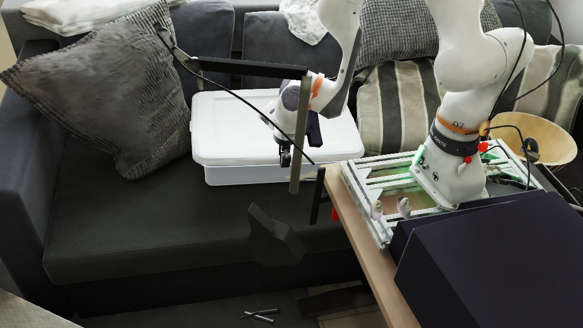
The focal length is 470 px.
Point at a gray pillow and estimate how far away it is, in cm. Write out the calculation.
Location: (102, 110)
Edges: (82, 38), (143, 177)
Span in the image = √((143 - 82)² + (177 - 38)²) = 152 px
True span ≈ 48.3 cm
Distance = focal length × true span / span in the image = 470 × 48.3 / 152 = 149.3 cm
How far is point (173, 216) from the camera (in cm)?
151.2
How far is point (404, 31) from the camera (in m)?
1.687
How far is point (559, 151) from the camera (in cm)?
173.3
